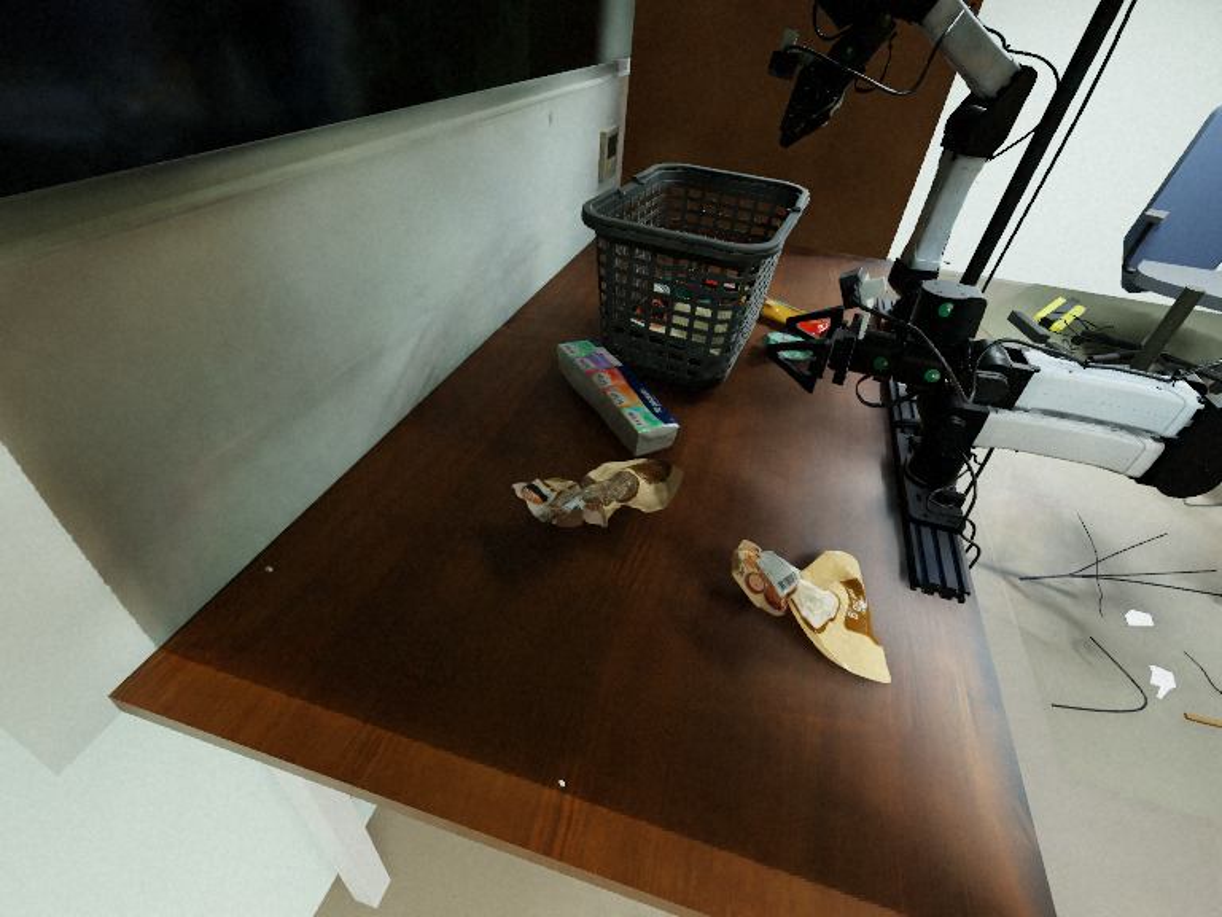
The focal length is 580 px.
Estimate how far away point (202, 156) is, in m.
0.53
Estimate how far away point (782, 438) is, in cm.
92.9
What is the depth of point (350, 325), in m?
0.73
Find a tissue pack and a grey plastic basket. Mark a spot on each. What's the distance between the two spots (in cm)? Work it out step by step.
Tissue pack: pixel (634, 427), depth ≈ 83.1 cm
Grey plastic basket: pixel (764, 257), depth ≈ 80.3 cm
Difference in the image plane ≈ 29.4 cm
Depth difference = 83.1 − 80.3 = 2.8 cm
Straight-line distance = √(difference in the image plane² + depth difference²) = √(29.4² + 2.8²) = 29.5 cm
